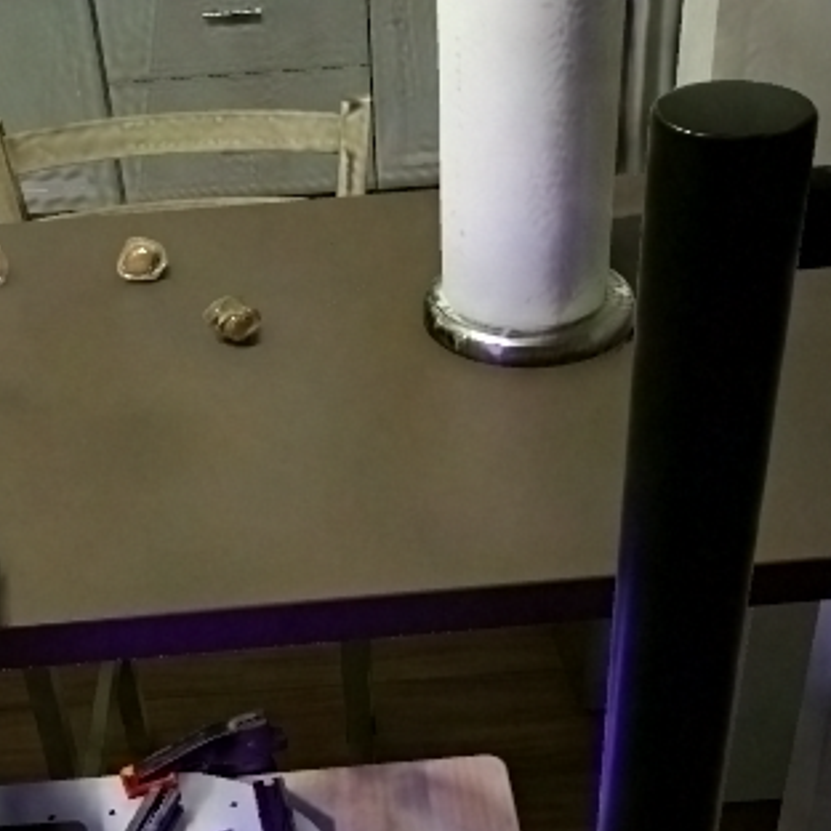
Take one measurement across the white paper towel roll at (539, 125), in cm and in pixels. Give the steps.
Actual size ~ 13.4 cm
Edge pixels: (440, 125), (617, 125)
Size in the image = 617 - 440 = 177 px
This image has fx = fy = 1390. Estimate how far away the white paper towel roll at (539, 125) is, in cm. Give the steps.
Distance from the camera = focal length * actual size / size in the image = 1390 * 13.4 / 177 = 105.2 cm
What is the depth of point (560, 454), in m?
1.023
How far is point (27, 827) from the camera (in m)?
0.856
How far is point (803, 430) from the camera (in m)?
1.030
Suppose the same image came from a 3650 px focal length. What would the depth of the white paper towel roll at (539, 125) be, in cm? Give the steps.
Distance from the camera = focal length * actual size / size in the image = 3650 * 13.4 / 177 = 276.3 cm
